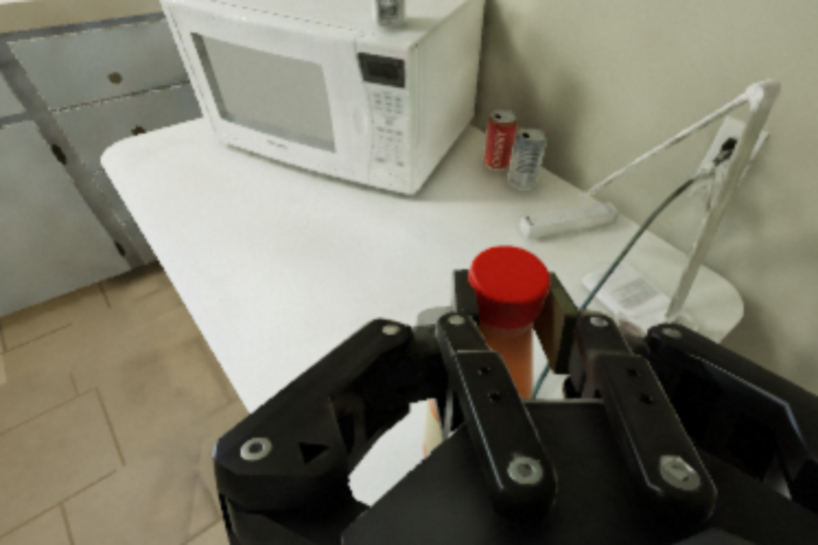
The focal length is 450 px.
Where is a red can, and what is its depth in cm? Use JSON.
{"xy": [504, 119], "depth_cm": 96.1}
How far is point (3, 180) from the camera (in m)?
1.259
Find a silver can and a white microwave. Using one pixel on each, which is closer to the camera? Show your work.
Silver can: at (526, 163), depth: about 93.6 cm
White microwave: at (298, 38), depth: about 76.8 cm
Compare the depths: 76.8 < 93.6
Closer to the camera: white microwave
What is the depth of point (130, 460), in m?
1.263
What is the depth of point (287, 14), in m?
0.795
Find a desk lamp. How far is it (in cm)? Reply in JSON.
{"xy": [644, 300], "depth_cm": 77.2}
